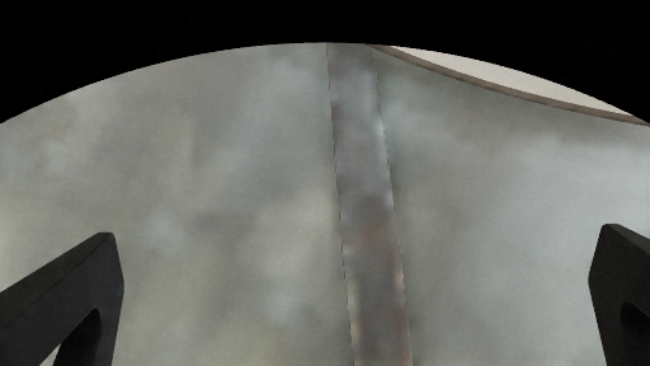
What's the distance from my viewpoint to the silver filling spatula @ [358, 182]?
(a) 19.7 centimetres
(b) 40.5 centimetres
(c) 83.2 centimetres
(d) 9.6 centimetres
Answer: (a)
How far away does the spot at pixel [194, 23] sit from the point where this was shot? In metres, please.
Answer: 0.018 metres
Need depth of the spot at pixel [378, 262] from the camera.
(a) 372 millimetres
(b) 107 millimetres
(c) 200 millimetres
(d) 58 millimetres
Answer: (c)
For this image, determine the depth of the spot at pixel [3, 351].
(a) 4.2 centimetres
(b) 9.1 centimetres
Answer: (b)
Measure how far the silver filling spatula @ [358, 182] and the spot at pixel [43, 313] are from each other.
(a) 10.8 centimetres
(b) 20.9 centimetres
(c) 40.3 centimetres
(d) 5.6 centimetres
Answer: (a)
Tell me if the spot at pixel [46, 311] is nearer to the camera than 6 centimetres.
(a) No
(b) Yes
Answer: (a)
